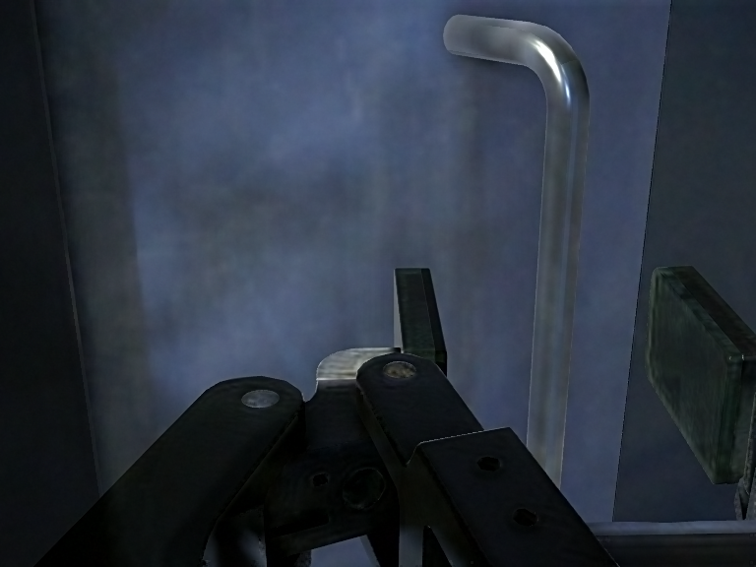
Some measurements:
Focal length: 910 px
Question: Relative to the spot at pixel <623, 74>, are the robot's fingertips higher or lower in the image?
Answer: lower

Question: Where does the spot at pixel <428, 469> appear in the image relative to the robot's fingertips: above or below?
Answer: below

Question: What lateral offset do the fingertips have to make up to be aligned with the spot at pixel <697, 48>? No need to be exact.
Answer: right: 2 inches

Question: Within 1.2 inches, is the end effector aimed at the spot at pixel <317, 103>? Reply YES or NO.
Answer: NO

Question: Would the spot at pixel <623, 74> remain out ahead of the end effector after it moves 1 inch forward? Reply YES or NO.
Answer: YES

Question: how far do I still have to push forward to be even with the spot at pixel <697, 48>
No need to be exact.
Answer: 3 inches

